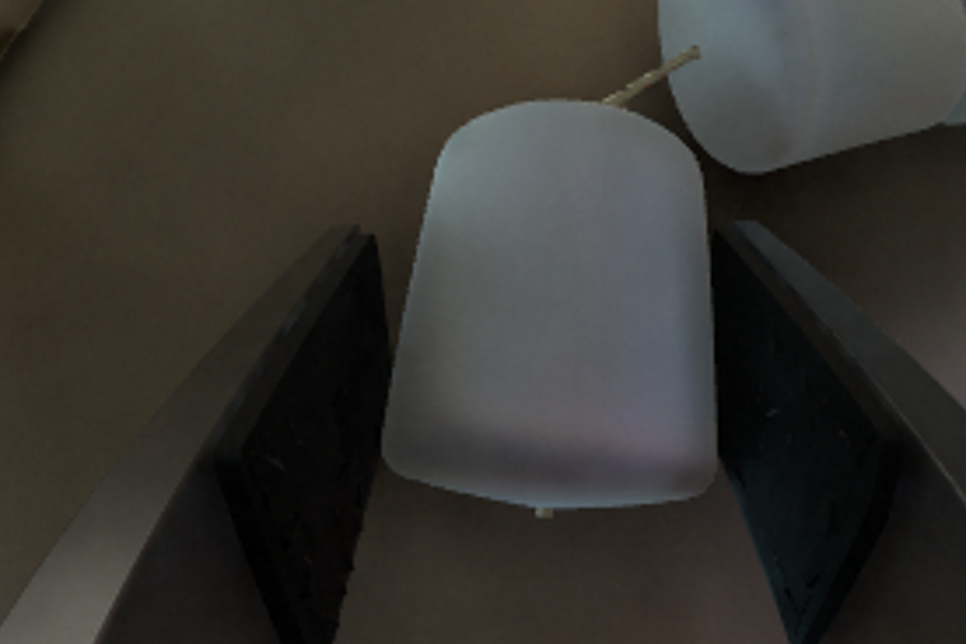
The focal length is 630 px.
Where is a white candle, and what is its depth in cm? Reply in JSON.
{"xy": [523, 285], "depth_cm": 5.7}
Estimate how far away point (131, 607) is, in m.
0.025
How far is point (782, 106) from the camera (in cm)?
6.9
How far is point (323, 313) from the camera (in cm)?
5.3
